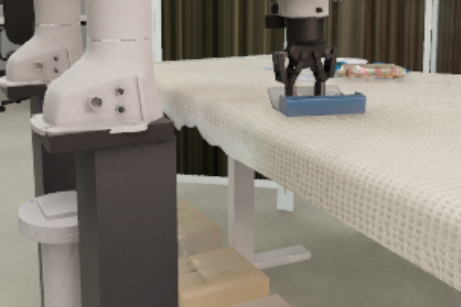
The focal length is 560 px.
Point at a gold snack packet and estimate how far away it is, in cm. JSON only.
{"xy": [349, 72], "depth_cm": 148.2}
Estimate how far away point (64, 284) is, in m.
1.178
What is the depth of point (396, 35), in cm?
207.3
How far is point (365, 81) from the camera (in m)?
1.454
